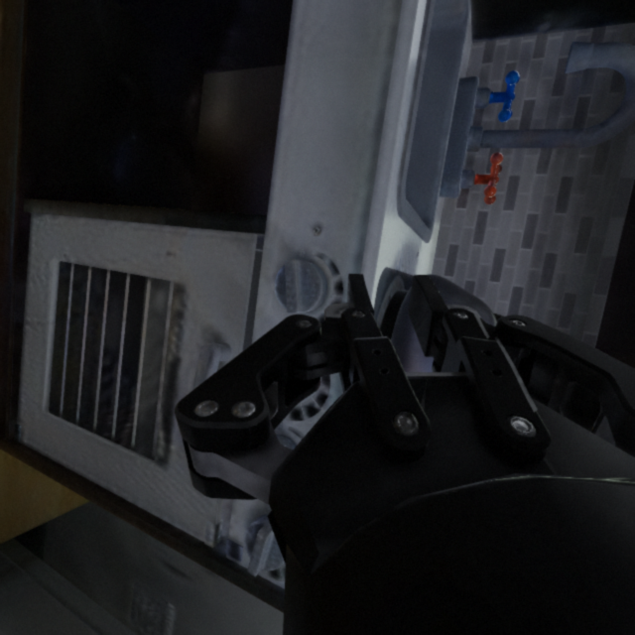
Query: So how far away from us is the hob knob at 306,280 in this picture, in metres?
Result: 0.27 metres, roughly.
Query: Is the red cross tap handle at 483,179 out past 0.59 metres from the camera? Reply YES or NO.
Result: NO
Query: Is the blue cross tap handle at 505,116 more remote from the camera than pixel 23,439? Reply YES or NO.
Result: NO
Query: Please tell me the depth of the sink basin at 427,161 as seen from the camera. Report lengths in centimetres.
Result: About 40 centimetres.
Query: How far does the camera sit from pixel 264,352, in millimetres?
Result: About 107 millimetres.
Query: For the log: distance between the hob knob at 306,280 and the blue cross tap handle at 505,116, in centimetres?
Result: It comes to 31 centimetres.
